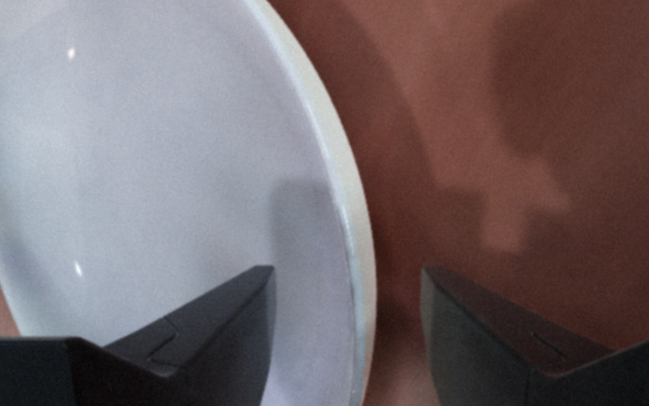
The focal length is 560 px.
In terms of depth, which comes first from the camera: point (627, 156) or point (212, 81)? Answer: point (627, 156)
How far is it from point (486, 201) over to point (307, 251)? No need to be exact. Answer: 5 cm
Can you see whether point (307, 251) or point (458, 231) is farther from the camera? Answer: point (307, 251)
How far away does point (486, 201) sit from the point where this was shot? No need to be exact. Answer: 12 cm
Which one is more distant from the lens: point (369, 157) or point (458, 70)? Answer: point (369, 157)
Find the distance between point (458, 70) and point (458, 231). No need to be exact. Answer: 4 cm
